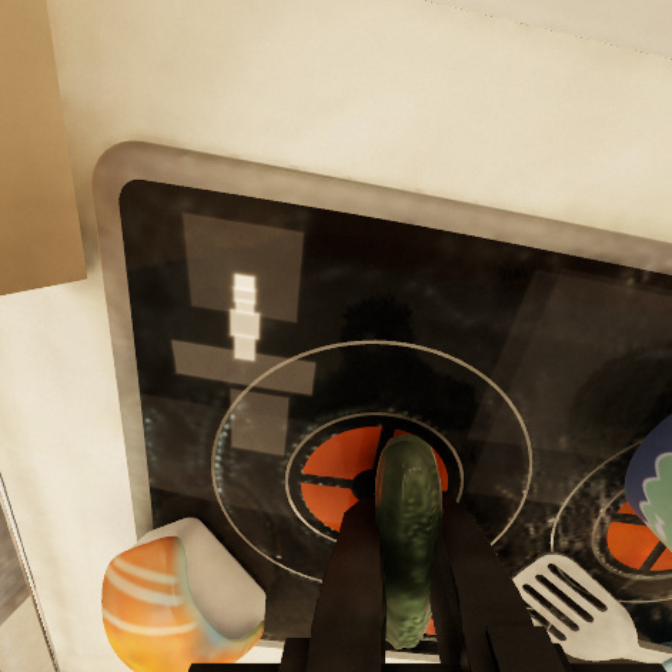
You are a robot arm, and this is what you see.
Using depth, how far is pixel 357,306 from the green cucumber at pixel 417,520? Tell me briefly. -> Best guess: 2 inches.
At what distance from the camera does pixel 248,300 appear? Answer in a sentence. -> It's 3 inches away.
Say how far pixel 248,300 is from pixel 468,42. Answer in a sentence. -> That's roughly 3 inches.
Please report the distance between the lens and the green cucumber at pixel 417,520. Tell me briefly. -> 3 inches, roughly.
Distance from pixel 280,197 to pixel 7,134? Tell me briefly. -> Around 2 inches.
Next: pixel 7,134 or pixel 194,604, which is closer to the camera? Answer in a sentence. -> Pixel 7,134 sits closer.
